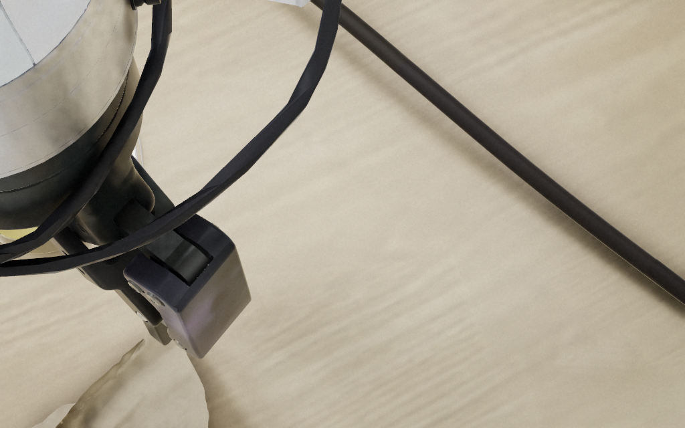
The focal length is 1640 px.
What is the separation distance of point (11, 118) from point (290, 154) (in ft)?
1.128

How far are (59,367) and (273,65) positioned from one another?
167 millimetres

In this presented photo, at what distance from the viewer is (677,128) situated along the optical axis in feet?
2.362

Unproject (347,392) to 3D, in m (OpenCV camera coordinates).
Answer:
(0.002, 0.074, 0.686)

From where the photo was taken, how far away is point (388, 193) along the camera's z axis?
719 mm

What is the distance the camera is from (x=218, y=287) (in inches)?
19.53

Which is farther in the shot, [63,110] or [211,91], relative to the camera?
[211,91]

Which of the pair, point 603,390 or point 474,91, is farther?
point 474,91

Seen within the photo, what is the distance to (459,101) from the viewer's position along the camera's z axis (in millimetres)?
708

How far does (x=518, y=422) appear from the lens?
0.676 metres

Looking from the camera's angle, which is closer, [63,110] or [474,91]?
[63,110]

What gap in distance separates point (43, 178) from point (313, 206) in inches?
11.28

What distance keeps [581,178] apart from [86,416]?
23.4 cm

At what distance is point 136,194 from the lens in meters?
0.488

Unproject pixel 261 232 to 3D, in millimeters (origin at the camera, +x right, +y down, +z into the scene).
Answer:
(-35, 8, 716)

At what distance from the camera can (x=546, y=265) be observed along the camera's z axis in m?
0.700

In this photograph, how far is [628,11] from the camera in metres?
0.744
